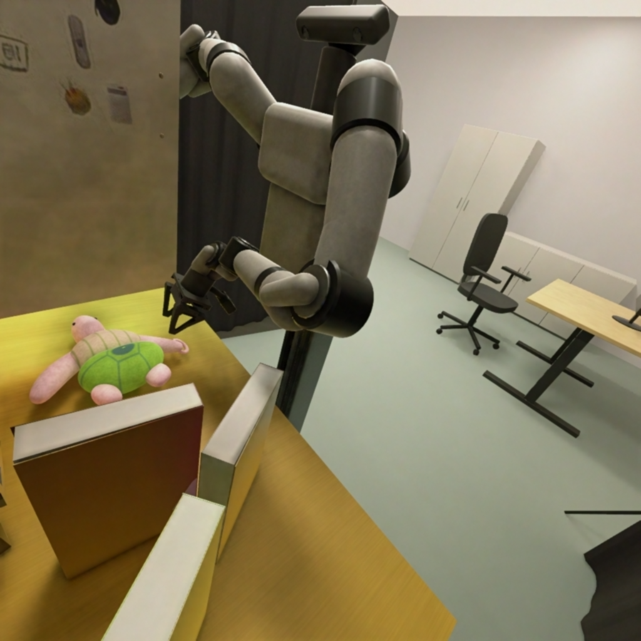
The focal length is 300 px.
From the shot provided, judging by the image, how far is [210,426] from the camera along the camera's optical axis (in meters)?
0.634

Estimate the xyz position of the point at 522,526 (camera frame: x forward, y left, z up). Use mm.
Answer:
(1461, -972, -990)

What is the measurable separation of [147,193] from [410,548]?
153.5 cm

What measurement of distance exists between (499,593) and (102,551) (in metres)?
1.481

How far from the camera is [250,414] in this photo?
36.5 cm

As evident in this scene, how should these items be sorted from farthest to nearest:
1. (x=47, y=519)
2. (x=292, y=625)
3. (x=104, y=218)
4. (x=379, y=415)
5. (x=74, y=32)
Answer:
(x=379, y=415) → (x=104, y=218) → (x=74, y=32) → (x=292, y=625) → (x=47, y=519)

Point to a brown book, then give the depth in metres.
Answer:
(139, 470), 0.354 metres

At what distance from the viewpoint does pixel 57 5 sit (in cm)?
42.1

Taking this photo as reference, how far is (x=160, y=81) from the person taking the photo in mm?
551

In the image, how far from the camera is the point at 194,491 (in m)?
0.452

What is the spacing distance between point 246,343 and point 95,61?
168.9 centimetres

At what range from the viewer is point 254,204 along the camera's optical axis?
173.1 centimetres

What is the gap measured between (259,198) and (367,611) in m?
1.759

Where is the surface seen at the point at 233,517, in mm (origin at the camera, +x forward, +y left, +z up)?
(463, 132, -301)

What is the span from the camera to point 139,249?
0.676 meters

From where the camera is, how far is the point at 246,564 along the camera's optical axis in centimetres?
45.8

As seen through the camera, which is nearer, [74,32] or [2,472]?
[2,472]

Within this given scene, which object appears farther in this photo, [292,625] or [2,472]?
[292,625]
